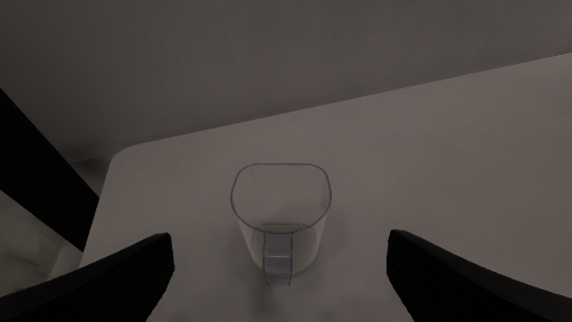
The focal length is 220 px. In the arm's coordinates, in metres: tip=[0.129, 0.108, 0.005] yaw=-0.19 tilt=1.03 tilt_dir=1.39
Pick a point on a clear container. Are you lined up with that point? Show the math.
Clear container: pixel (283, 246)
Going straight down, the gripper lands at: (285, 310)
Gap right in the picture ≈ 0.000 m
Gap up in the picture ≈ 0.011 m
Picture right, in the arm's axes = (cos(yaw), sin(yaw)) = (cos(-0.19), sin(-0.19)) = (0.982, -0.189)
Picture up, in the arm's axes = (-sin(yaw), cos(yaw)) = (0.189, 0.982)
Move = gap right × picture right + gap up × picture up = 0.000 × (0.982, -0.189) + 0.011 × (0.189, 0.982) = (0.002, 0.011) m
Goal = tip + move = (0.129, 0.108) + (0.002, 0.011) = (0.131, 0.119) m
Length of the move = √(0.002² + 0.011²) = 0.011 m
Lined up (within 0.02 m)? 0.011 < 0.02, so yes
